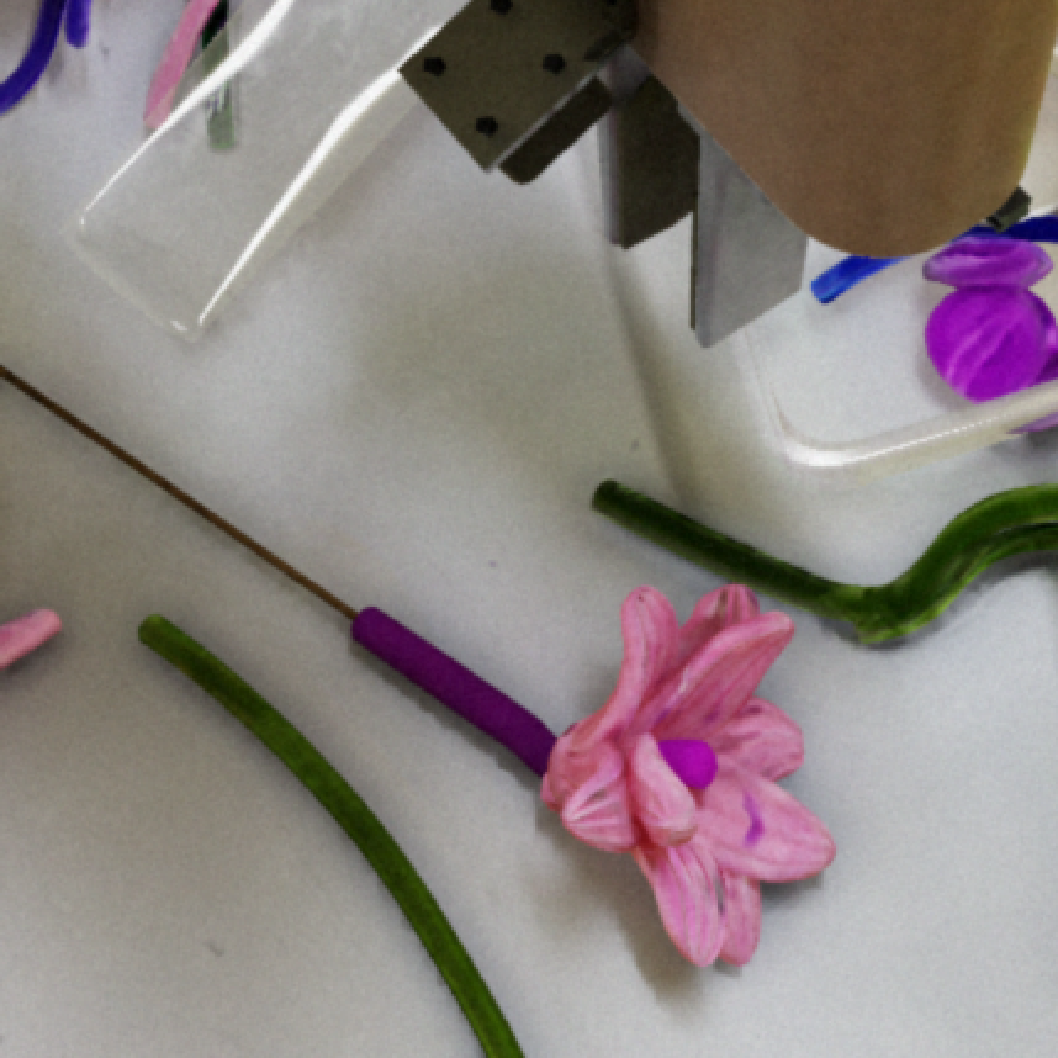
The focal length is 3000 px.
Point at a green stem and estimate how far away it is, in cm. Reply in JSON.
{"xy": [351, 810], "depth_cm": 67.7}
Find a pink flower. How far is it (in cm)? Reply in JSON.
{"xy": [642, 795], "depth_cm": 62.6}
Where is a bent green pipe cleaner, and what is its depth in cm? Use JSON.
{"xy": [669, 529], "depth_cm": 69.9}
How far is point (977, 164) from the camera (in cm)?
50.0
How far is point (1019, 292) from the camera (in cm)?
70.8
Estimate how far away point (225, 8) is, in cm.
73.7
